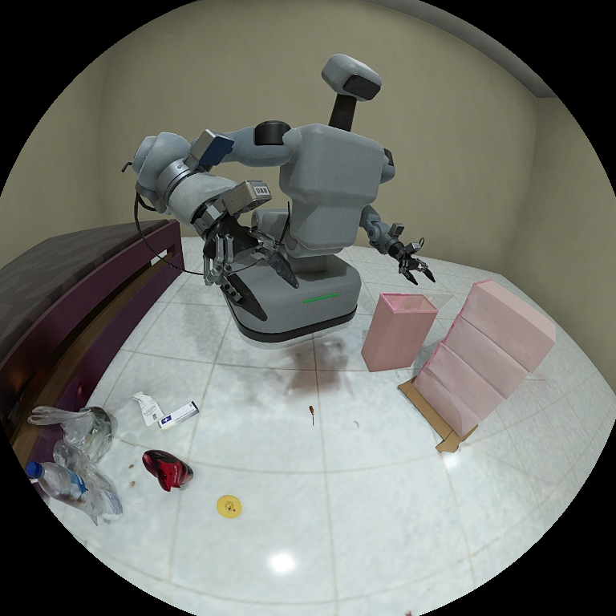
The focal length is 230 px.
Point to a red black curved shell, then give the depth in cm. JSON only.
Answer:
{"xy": [160, 467], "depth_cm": 34.1}

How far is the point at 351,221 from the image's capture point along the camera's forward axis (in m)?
0.68

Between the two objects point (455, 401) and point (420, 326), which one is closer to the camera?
point (455, 401)

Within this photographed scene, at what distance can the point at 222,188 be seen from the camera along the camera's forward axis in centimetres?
24.7

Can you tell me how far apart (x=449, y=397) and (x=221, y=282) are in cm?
78.1

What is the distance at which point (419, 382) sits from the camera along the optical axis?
0.75m

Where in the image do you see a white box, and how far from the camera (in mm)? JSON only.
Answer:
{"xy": [171, 418], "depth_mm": 548}

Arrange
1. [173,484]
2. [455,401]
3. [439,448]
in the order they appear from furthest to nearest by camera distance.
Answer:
[455,401] > [439,448] > [173,484]

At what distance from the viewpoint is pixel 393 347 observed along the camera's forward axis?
783mm

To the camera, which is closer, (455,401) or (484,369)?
(484,369)

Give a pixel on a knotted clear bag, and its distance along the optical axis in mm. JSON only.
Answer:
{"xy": [92, 420], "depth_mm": 372}

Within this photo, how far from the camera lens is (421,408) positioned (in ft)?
2.26

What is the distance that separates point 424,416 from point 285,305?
2.087ft

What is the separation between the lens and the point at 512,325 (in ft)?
1.40

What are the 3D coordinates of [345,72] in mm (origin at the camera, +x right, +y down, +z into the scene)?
(99, -626, 359)

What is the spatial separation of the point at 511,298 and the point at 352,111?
736 mm

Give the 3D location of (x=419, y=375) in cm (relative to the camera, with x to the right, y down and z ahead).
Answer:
(41.7, 25.4, 75.1)

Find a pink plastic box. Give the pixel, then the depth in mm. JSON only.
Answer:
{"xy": [407, 323], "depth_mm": 725}

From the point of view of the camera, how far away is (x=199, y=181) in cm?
22.7

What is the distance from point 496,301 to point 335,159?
0.58 meters

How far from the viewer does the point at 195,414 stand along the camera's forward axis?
60.2 cm
